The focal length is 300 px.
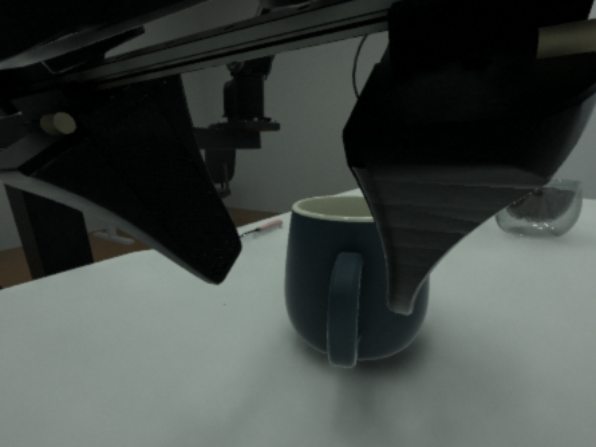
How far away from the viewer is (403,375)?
158 millimetres

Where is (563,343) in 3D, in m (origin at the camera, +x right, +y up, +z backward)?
(0.170, -0.078, -0.181)

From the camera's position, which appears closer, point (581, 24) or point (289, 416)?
point (581, 24)

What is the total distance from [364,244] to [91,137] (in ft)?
0.373

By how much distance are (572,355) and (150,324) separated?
275mm

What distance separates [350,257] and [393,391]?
0.076m

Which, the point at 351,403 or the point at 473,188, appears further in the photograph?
the point at 351,403

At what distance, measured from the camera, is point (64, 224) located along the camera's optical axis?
30.52 inches

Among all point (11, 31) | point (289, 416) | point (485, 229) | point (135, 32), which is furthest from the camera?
point (485, 229)

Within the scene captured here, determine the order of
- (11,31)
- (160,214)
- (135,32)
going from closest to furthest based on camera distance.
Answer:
(11,31) < (135,32) < (160,214)

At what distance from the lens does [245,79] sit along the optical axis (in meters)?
0.696

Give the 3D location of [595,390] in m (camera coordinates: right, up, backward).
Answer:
(0.153, -0.087, -0.144)

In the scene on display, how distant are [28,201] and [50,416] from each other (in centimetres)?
77.3

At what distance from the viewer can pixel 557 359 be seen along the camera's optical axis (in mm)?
167

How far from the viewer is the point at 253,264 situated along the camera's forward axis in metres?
0.329

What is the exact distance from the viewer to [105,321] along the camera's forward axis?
8.66 inches

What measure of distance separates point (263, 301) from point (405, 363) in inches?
4.73

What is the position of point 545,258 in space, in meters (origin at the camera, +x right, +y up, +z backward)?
(0.280, -0.043, -0.327)

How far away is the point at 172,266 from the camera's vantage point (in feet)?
1.068

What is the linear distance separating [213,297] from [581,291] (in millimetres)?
319

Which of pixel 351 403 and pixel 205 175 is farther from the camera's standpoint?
pixel 351 403

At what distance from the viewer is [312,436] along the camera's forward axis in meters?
0.124

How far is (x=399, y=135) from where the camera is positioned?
3.0 centimetres
